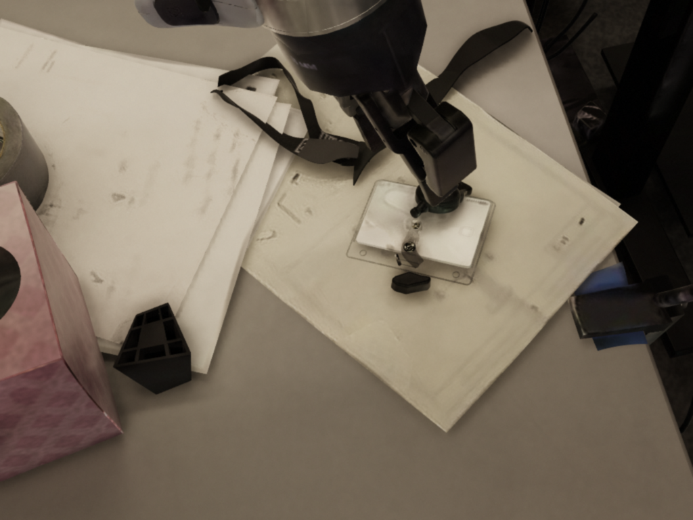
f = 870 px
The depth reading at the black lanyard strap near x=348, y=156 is 621 mm.
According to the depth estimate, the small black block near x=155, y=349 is 549 mm from the camera.
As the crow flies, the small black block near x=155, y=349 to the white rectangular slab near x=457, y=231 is 214 mm.
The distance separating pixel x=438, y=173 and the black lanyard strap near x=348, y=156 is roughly 173 mm.
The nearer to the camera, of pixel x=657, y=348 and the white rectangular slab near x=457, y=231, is the white rectangular slab near x=457, y=231.
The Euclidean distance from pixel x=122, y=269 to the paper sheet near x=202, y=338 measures 78 mm.
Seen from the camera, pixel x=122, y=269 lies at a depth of 595 mm.
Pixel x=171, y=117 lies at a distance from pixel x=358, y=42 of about 282 mm.
